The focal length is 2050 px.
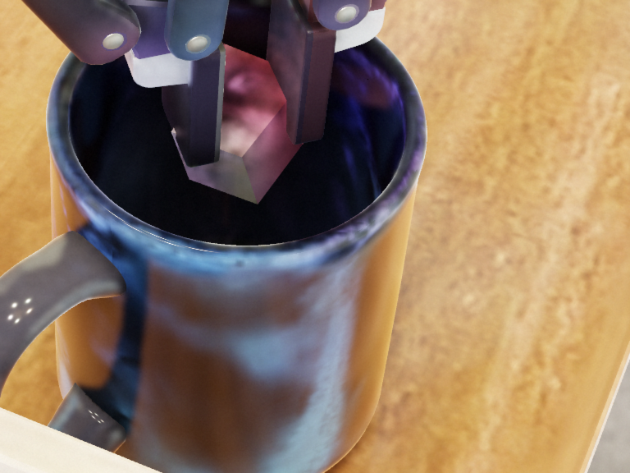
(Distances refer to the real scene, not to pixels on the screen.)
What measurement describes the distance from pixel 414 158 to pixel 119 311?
0.235 ft

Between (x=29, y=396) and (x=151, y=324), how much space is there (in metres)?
0.08

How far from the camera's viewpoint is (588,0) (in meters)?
0.62

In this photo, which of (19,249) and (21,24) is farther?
(21,24)

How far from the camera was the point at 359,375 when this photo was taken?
47.2 cm

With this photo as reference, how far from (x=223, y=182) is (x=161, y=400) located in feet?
0.17

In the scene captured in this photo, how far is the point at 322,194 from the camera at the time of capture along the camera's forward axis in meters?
0.51

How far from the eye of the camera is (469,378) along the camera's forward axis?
0.52 metres

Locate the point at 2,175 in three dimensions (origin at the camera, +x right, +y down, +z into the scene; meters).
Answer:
(-0.084, -0.016, 0.553)

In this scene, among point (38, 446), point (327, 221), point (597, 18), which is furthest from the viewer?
point (597, 18)

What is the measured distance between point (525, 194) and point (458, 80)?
0.149 ft

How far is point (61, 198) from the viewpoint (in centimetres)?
43.8

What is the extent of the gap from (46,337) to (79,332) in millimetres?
59

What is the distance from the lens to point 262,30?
1.551ft

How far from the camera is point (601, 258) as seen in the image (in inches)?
21.72

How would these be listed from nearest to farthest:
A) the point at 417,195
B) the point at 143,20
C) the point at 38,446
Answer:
the point at 38,446, the point at 143,20, the point at 417,195

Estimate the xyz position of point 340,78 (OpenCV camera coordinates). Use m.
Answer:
(0.006, -0.036, 0.473)

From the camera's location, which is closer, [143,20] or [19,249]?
[143,20]

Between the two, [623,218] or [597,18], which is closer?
[623,218]

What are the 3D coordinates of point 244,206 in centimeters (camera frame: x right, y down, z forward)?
(-1.8, -0.8, 52.1)

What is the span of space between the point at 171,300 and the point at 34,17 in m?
0.19

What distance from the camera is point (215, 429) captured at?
463 millimetres

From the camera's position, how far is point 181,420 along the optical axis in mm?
461
